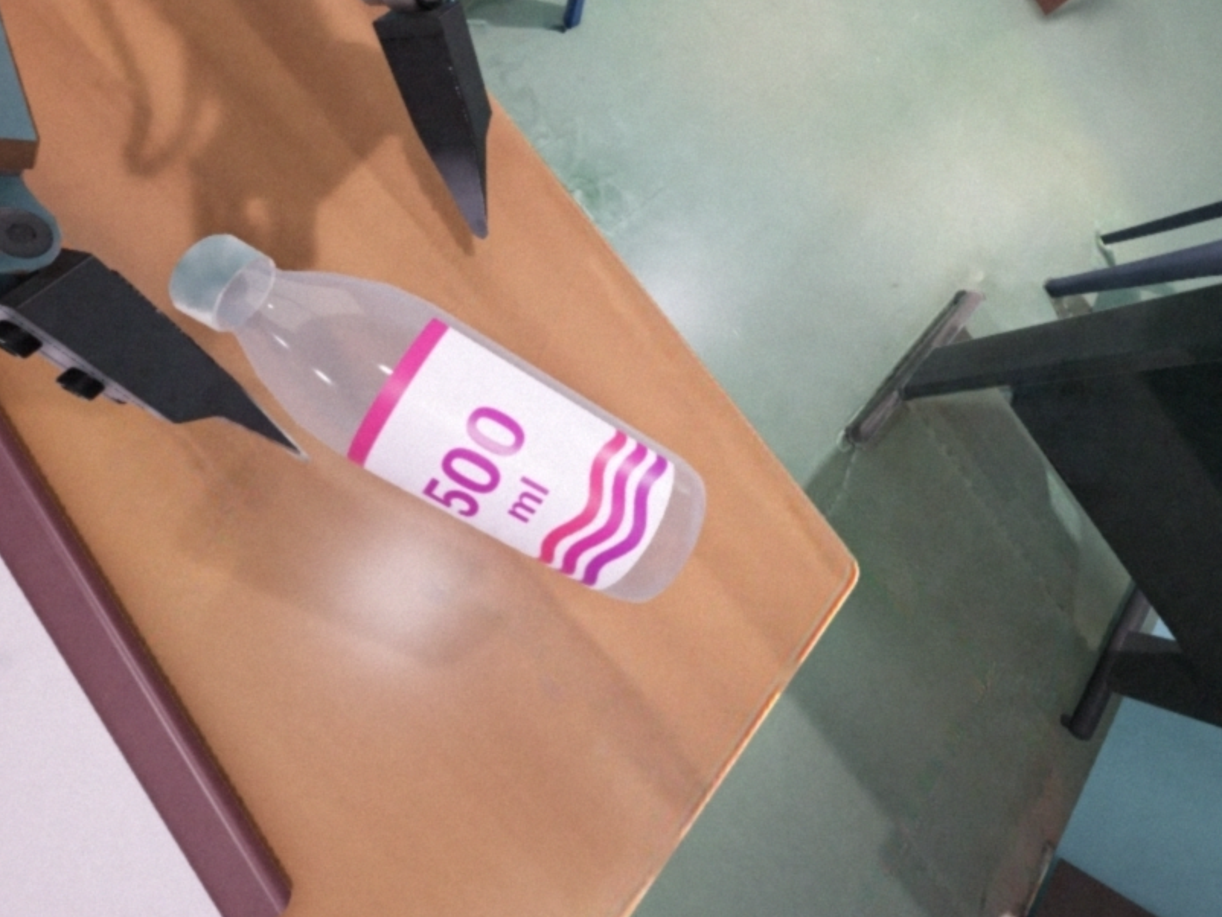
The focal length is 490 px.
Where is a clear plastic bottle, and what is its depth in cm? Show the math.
Pixel: (403, 348)
Edge pixels: (230, 283), (685, 563)
Size in pixels = sqrt((685 - 230)^2 + (563 - 283)^2) = 534 px
Physical size ≈ 17.5 cm
Depth = focal length * physical size / size in pixels = 490 * 17.5 / 534 = 16.1 cm
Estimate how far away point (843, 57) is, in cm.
138.7
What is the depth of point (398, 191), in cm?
22.1
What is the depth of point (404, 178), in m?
0.223
